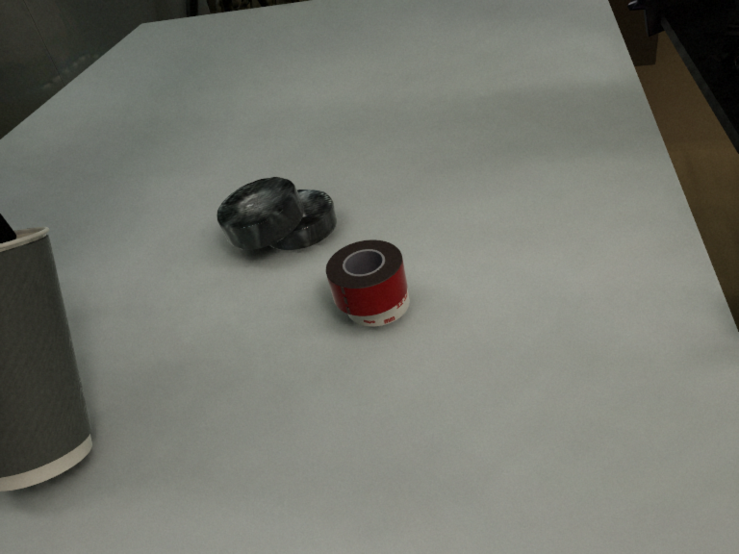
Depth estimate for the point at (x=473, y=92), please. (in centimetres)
73.1

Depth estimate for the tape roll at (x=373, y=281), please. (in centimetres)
42.7

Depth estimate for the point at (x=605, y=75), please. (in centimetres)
70.8

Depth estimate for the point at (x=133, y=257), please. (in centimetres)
58.5

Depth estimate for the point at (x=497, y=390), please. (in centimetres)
39.6

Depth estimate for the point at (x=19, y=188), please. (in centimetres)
74.1

